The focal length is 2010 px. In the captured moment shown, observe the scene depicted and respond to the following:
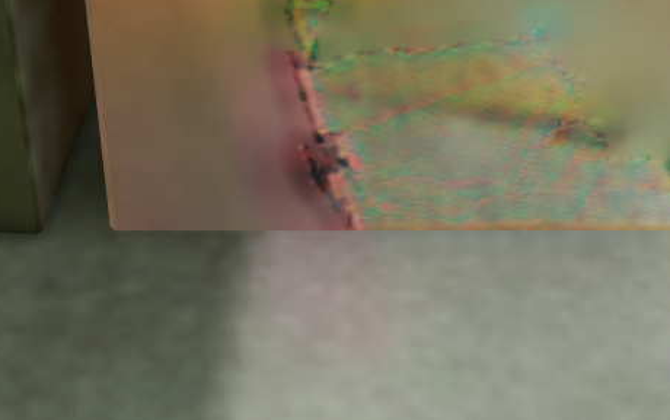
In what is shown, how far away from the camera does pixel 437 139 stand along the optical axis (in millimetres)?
1426

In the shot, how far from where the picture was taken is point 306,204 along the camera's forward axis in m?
1.470

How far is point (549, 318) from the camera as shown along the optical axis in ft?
4.648

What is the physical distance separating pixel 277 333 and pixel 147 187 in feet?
0.488

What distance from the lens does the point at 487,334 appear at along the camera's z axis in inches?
55.34

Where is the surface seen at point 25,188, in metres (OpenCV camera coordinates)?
(-0.223, -0.015, 1.458)

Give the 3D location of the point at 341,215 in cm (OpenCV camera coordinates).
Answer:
(0.5, 0.4, 147.6)

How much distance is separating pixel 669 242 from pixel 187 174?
1.171 ft

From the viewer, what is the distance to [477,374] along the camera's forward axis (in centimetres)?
137.8

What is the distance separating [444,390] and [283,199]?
198 mm

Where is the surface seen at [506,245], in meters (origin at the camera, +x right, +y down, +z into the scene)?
(0.126, 0.026, 1.473)

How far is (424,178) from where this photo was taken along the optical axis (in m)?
1.451

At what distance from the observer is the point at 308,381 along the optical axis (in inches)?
54.13

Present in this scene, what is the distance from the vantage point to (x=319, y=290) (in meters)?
1.440

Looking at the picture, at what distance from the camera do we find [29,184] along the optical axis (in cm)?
145.5

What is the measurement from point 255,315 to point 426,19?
244mm

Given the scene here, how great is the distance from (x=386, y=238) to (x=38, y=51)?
0.939 feet
